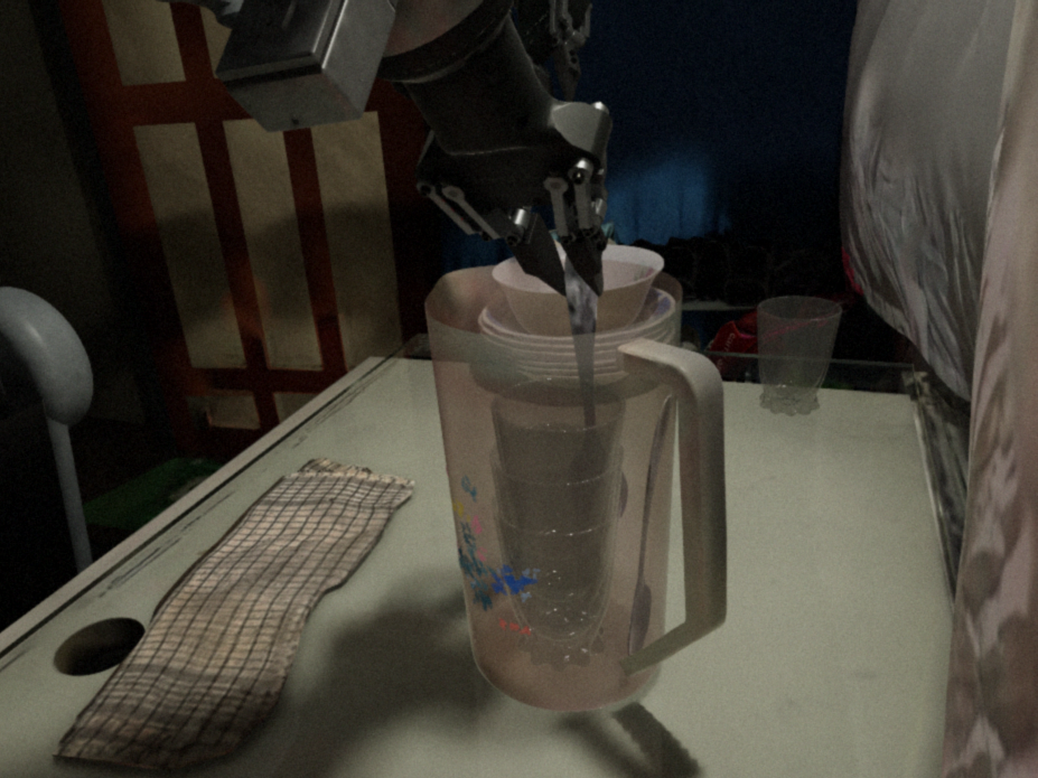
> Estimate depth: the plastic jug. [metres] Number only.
0.387
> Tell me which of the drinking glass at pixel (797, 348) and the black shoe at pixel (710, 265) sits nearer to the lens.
drinking glass
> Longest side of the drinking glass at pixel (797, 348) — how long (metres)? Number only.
0.117
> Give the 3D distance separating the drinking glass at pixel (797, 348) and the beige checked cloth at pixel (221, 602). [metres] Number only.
0.548
